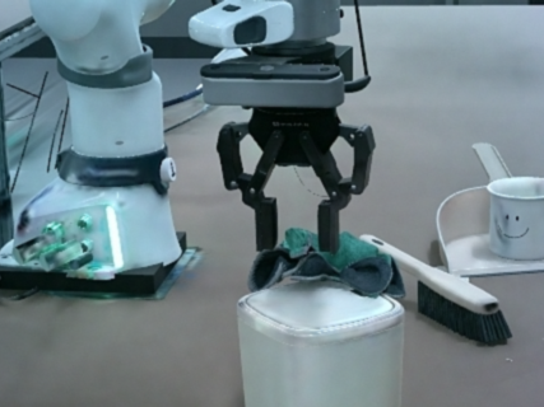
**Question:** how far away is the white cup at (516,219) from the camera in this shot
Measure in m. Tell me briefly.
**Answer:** 1.94 m.

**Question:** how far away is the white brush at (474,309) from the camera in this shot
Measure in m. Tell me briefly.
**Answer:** 1.70 m.

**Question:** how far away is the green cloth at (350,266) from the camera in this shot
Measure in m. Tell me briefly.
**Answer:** 1.50 m.

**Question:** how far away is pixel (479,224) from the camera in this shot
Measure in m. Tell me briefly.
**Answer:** 2.06 m.

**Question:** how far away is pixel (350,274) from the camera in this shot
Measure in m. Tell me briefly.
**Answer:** 1.49 m.

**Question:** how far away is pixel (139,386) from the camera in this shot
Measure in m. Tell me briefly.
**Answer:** 1.61 m.

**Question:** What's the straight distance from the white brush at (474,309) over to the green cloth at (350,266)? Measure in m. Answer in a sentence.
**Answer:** It comes to 0.25 m.

